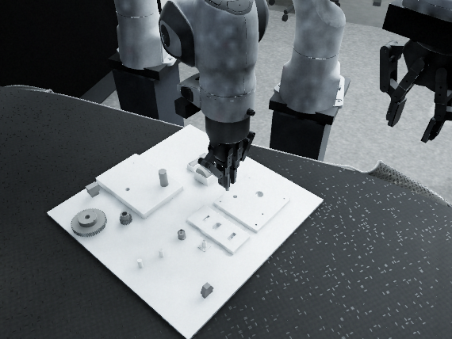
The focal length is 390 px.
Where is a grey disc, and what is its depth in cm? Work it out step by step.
Location: (83, 220)
Endpoints: (73, 230), (105, 214)
Size in pixels = sqrt((105 - 73)^2 + (230 - 214)^2) = 36 px
Physical size: about 6.2 cm
Distance = focal length * physical size / size in pixels = 390 * 6.2 / 36 = 67.2 cm
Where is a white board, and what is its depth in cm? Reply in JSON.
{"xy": [239, 226], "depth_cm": 74.6}
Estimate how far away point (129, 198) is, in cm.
77.0
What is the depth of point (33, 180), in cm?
82.4
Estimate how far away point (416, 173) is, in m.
2.064
